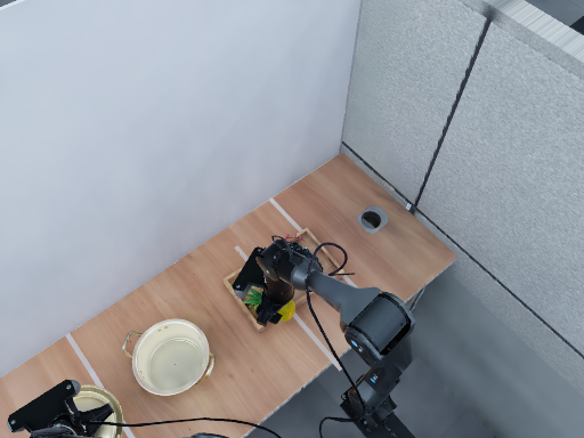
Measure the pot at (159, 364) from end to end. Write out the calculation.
Physical size ≈ 16.7 cm
Opposite edges: (133, 372), (206, 338)
Apparent size = √((206 − 133)² + (372 − 338)²) = 81 px
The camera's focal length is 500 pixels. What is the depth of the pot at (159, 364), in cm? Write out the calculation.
Distance = focal length × physical size / apparent size = 500 × 16.7 / 81 = 103.1 cm
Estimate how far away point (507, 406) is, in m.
1.558
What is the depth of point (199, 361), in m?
1.148
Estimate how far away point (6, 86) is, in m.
0.659
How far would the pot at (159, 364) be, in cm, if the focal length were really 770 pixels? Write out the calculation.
Distance = focal length × physical size / apparent size = 770 × 16.7 / 81 = 158.8 cm
